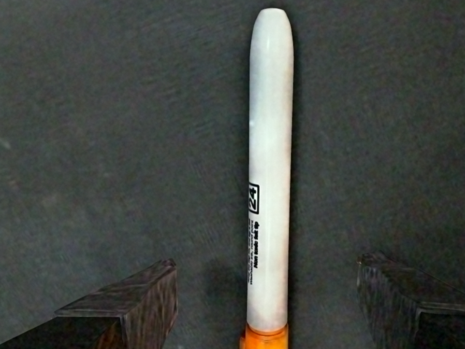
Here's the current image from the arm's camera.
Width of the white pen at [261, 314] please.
about 1.1 cm
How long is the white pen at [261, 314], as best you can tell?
about 8.7 cm
